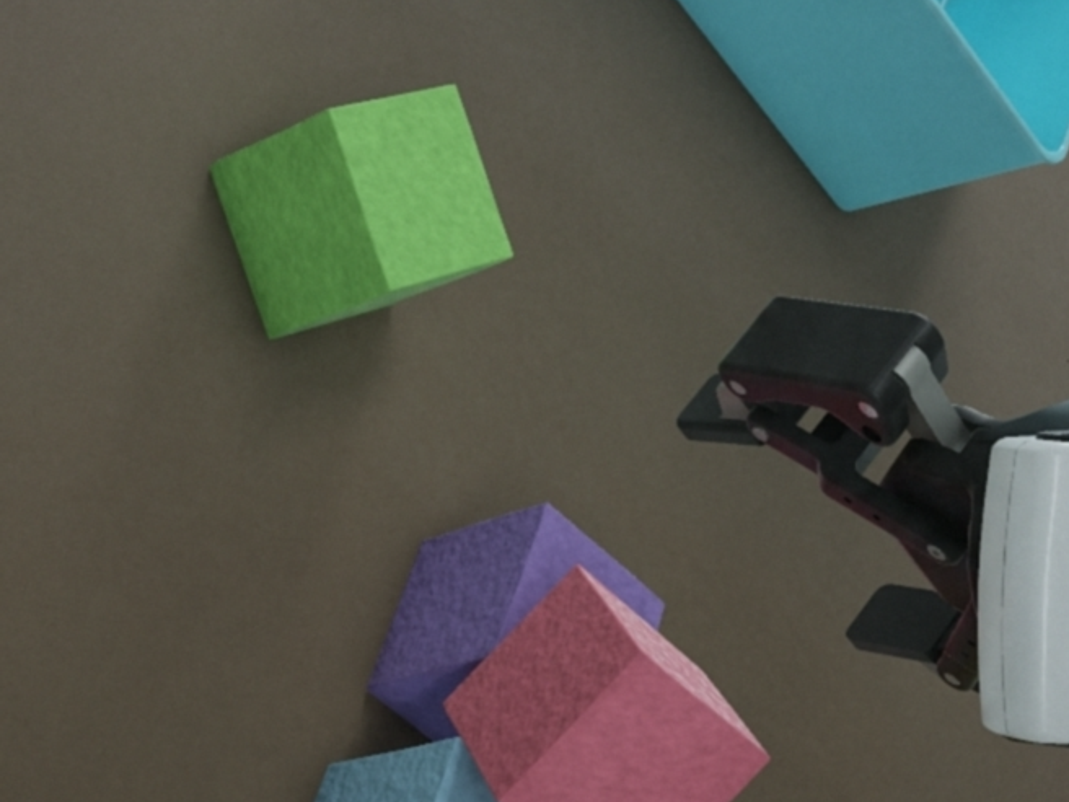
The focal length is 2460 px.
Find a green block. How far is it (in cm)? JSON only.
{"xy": [302, 245], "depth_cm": 79.9}
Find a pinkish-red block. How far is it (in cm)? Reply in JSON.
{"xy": [574, 688], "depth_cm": 72.8}
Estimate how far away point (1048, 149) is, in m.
1.033
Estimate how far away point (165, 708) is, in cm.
75.0
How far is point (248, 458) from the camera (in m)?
0.800
